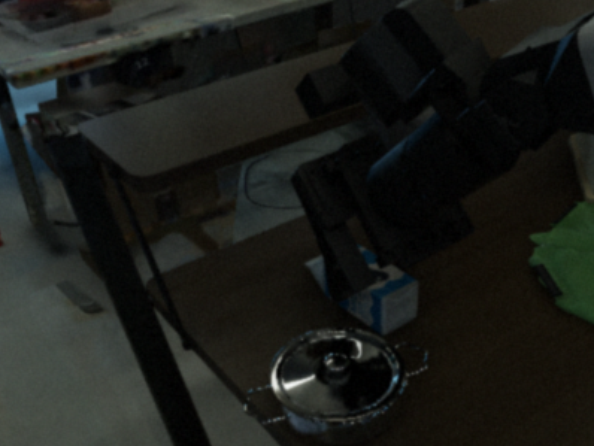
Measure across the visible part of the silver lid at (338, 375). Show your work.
Actual size ≈ 9.9 cm
Endpoints: (269, 375), (405, 375)
Size in pixels = 405 − 269 = 136 px
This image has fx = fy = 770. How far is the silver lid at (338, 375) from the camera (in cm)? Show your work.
Distance = focal length × actual size ÷ size in pixels = 770 × 9.9 ÷ 136 = 56.1 cm
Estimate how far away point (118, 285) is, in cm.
69.5
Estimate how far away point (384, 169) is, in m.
0.533
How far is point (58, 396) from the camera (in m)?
1.619
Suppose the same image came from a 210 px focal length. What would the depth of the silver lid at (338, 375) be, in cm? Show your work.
Distance = focal length × actual size ÷ size in pixels = 210 × 9.9 ÷ 136 = 15.3 cm
